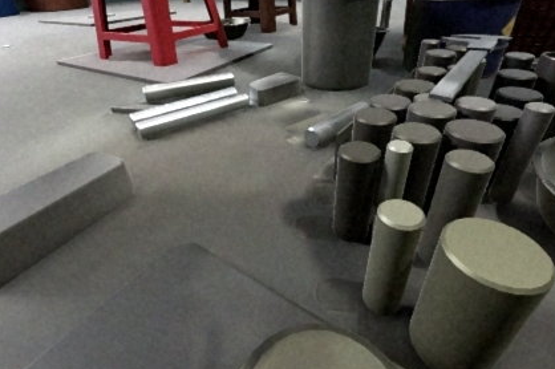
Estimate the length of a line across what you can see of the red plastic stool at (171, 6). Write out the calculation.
Physical size ≈ 35.2 cm
Edges: (94, 18), (214, 0)
Size in the image = √((214 − 94)² + (18 − 0)²) = 121 px
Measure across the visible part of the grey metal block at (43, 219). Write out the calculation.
Physical size ≈ 7.4 cm
Edges: (25, 183), (58, 249)
Size in the image = √((58 − 25)² + (249 − 183)²) = 74 px
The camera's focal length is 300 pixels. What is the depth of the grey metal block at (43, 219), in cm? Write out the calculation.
Depth = focal length × physical size ÷ size in the image = 300 × 7.4 ÷ 74 = 30.0 cm
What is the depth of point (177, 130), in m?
0.48
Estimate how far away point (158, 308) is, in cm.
17.5
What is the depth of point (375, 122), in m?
0.25
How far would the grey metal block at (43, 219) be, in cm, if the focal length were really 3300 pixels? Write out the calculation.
Depth = focal length × physical size ÷ size in the image = 3300 × 7.4 ÷ 74 = 330.0 cm
